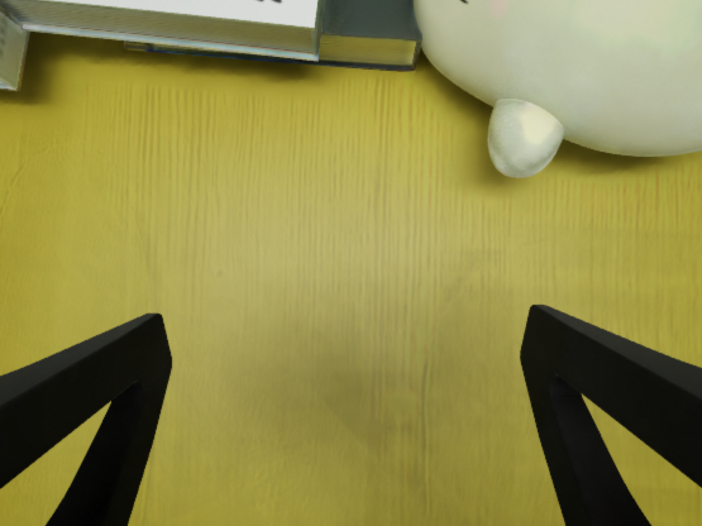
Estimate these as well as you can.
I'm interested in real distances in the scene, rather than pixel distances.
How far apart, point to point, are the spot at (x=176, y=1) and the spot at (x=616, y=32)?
around 19.8 centimeters
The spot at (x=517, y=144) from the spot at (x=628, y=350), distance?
around 18.5 centimeters
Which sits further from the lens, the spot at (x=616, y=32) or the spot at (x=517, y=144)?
the spot at (x=517, y=144)
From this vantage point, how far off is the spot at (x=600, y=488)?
around 8.0 centimeters
